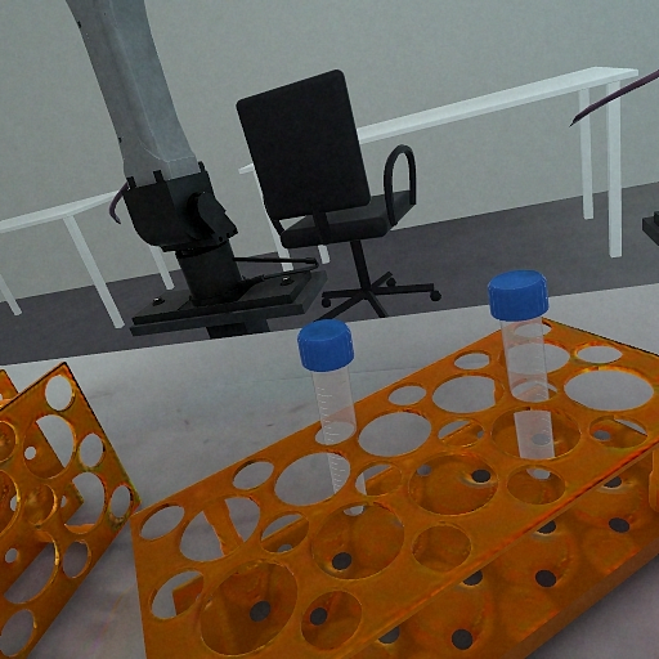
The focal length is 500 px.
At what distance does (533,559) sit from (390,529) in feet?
0.191

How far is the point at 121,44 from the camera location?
1.465 ft

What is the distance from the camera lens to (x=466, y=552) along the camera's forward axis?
19.8cm

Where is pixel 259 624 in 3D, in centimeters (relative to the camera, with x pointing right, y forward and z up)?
(-2.7, 19.4, -11.6)

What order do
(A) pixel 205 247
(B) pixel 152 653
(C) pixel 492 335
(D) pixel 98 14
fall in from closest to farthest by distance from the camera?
(B) pixel 152 653 < (C) pixel 492 335 < (D) pixel 98 14 < (A) pixel 205 247

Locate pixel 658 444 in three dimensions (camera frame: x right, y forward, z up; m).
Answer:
(0.109, 0.164, -0.038)

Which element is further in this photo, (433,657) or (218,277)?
(218,277)

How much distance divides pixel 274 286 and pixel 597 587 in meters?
0.437

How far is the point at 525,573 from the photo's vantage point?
182 mm

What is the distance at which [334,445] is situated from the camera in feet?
0.675

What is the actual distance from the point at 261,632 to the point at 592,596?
121mm

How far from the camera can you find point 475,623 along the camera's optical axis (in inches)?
6.72

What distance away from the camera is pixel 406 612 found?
134 millimetres

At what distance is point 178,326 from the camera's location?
573mm

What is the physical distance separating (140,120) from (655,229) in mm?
488

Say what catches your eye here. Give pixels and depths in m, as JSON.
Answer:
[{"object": "blue capped test tube", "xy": [335, 395], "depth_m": 0.197}, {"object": "orange rack", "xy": [35, 520], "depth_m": 0.281}]

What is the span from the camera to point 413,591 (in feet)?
0.455
